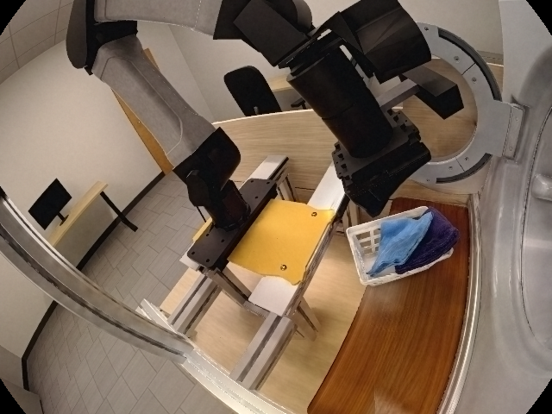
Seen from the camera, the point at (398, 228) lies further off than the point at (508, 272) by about 0.152 metres.
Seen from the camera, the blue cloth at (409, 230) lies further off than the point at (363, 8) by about 0.184 metres.
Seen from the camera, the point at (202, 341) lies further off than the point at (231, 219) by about 0.126 metres.
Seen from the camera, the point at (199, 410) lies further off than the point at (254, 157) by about 0.254 metres.
